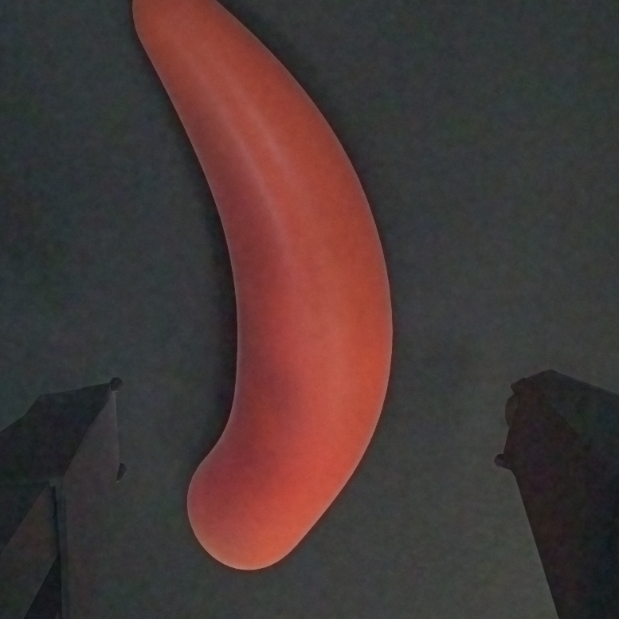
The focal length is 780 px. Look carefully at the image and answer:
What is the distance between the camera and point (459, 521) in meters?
0.15

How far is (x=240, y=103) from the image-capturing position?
8.5 cm

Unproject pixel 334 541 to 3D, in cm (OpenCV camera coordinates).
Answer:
(0.5, 4.5, 15.2)

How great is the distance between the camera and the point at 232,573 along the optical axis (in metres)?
0.16

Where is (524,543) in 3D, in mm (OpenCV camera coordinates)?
(42, 46, 154)

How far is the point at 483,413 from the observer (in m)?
0.13

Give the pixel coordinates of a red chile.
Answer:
(260, 509)

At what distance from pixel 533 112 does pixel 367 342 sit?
0.117ft

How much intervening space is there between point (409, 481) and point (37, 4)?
9.9 centimetres

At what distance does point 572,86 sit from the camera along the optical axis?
97 mm

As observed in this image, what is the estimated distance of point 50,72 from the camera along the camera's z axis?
9.4 centimetres

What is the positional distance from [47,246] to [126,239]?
0.037 ft

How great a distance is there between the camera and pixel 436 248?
11.1cm

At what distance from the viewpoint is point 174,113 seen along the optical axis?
0.320 ft

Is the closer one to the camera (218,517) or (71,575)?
(71,575)

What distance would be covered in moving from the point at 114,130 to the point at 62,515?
48mm

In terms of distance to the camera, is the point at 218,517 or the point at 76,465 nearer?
the point at 76,465

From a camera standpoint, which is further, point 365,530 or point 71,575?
point 365,530
